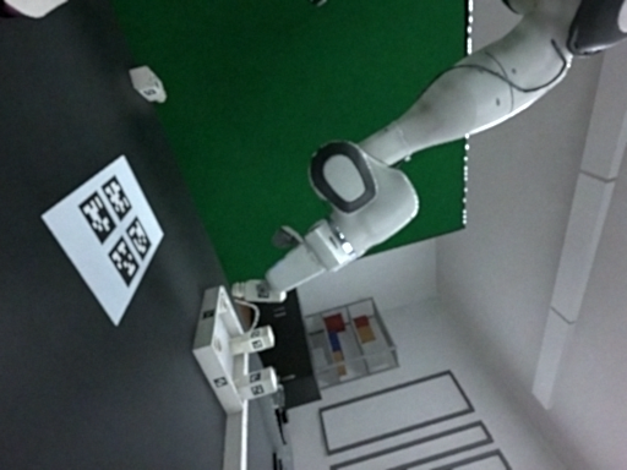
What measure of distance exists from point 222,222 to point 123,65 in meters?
0.569

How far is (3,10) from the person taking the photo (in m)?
0.298

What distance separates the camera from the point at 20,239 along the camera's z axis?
26.3cm

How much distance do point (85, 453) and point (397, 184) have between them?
465mm

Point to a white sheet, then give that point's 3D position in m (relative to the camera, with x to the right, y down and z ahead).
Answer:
(109, 227), at (-0.236, -0.009, 0.393)

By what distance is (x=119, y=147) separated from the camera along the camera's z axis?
0.474 m

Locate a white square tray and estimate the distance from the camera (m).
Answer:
(211, 353), 0.537 m

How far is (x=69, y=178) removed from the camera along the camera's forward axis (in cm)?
34.4

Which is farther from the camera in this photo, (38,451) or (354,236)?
(354,236)

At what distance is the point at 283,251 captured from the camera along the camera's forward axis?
45.66 inches

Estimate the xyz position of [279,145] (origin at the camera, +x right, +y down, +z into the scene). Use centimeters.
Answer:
(-10.0, -26.6, 100.4)

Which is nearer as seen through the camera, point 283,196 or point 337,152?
point 337,152

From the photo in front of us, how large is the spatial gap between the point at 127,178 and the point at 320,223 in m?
0.282

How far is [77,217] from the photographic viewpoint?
340 millimetres

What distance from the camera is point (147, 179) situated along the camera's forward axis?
54.1cm

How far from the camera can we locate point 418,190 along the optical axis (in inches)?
45.02

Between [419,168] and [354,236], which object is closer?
[354,236]

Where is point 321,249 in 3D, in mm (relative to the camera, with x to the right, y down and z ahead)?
(11, 20, 481)

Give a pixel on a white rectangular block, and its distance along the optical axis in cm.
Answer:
(257,384), 60.0 cm

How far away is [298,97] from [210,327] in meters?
0.686
